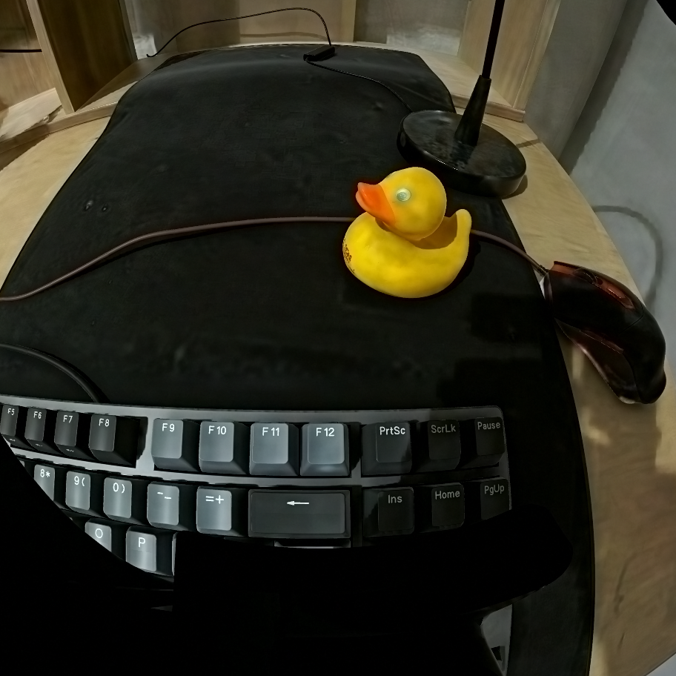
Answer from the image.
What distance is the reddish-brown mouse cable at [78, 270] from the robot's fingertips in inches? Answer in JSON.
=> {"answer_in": 9.0}
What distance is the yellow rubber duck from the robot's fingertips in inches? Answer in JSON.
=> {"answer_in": 7.1}
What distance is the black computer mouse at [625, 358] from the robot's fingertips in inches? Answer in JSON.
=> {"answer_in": 8.6}
